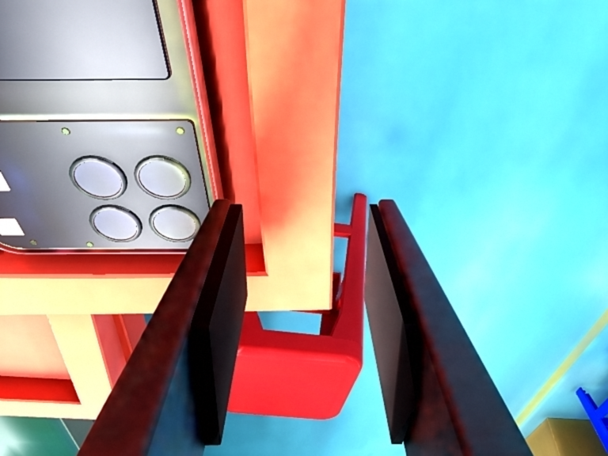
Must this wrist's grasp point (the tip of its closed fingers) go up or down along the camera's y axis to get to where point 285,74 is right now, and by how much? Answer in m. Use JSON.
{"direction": "up", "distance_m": 0.041}

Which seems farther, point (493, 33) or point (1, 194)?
point (493, 33)

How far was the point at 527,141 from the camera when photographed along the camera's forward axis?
114.9 cm

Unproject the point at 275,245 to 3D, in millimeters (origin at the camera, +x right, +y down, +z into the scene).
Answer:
(-9, 5, 157)

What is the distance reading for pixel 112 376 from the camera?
0.275 m

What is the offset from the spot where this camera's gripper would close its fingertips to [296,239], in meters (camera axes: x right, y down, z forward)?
(-0.002, -0.003, 0.019)

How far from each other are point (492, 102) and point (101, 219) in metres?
1.066

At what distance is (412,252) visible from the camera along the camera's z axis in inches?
4.11

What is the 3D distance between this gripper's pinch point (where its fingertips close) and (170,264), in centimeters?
5.7

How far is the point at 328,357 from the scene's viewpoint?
3.165 ft

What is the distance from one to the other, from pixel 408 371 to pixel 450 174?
1.191m

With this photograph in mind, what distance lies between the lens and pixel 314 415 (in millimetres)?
1137

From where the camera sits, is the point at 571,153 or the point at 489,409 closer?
the point at 489,409

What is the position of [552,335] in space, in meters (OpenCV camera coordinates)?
(0.834, 0.360, 1.711)

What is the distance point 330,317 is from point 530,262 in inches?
23.37

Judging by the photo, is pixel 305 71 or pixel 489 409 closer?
pixel 489 409

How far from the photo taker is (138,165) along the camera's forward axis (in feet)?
0.454

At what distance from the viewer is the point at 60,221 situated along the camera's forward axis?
15.5 cm

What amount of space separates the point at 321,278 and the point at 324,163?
1.86 inches

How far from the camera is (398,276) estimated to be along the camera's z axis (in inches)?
3.84

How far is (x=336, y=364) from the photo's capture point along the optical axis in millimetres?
976

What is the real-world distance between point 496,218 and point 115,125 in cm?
131.1

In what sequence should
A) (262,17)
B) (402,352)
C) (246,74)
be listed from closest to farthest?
(402,352), (262,17), (246,74)

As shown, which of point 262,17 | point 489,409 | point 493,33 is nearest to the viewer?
point 489,409

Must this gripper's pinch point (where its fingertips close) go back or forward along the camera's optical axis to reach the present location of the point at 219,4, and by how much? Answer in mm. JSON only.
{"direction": "back", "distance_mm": 19}

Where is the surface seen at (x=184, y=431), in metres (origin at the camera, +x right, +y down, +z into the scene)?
(-0.019, 0.032, 0.080)

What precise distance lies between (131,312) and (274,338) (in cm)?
80.5
